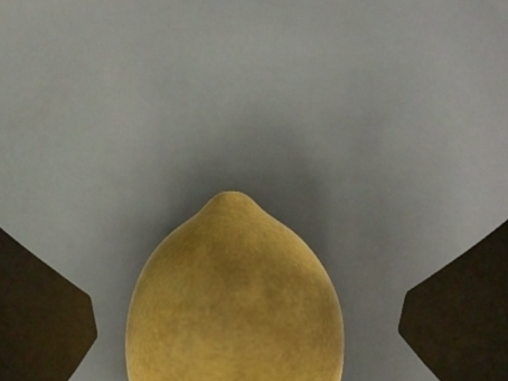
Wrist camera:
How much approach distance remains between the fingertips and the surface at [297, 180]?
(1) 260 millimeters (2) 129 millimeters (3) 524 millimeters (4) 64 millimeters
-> 4
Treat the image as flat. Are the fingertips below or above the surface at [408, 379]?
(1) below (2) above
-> 2
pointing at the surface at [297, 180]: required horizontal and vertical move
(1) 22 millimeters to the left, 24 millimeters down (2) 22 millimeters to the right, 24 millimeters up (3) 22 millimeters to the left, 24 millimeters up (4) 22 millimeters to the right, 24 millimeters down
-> 2
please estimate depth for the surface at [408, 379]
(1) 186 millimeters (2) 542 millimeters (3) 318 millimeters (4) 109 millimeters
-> 4
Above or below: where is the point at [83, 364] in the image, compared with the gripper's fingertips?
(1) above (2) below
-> 2
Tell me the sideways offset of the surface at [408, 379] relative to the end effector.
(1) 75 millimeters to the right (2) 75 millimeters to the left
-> 1
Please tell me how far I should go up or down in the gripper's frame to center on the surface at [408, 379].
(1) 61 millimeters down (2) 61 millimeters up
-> 1
